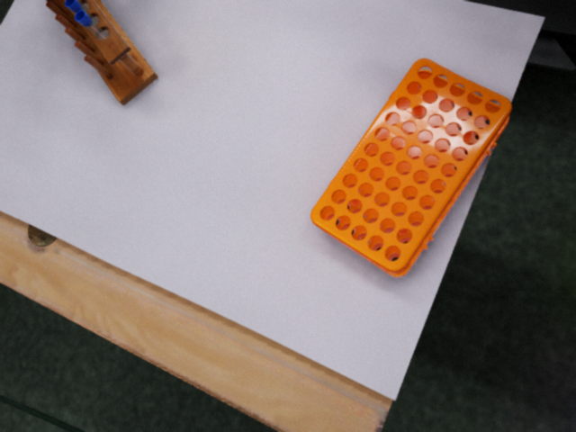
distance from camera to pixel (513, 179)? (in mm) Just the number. 1184
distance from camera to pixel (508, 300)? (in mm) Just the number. 1127
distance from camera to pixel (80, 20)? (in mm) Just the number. 671
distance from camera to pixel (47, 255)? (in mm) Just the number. 764
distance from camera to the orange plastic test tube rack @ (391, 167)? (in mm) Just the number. 603
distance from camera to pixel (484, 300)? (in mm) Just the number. 1138
